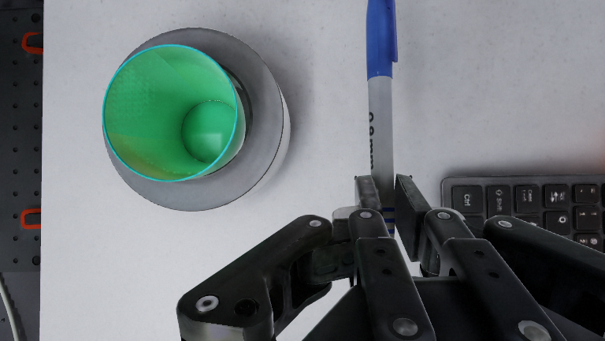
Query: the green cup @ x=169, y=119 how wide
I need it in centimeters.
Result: That'd be about 7.9 cm.
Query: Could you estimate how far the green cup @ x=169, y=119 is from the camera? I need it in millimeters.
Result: The depth is 260 mm.
